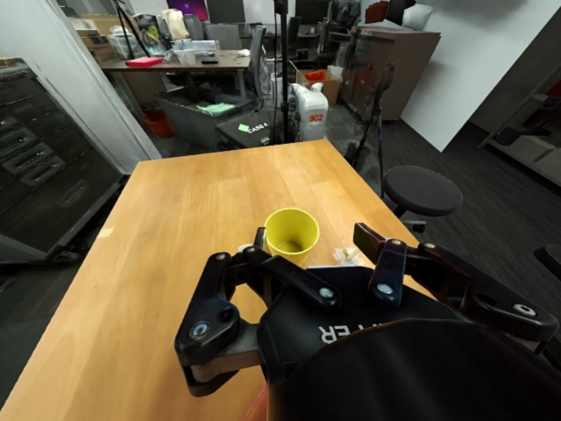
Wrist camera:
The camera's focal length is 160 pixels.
Input: Tell me how far into the scene point (161, 420) sits, measured from the camera. [centimetres] Digits only.
Output: 17.3
Input: Estimate the camera's range to point (365, 302). [centimetres] Digits only.
Output: 7.2
Input: Compute the depth of point (169, 360) in camera coordinates. [centimetres] Digits only.
Output: 20.3
Input: Of the two, point (160, 296) and point (59, 128), which one is farther back?
Output: point (59, 128)
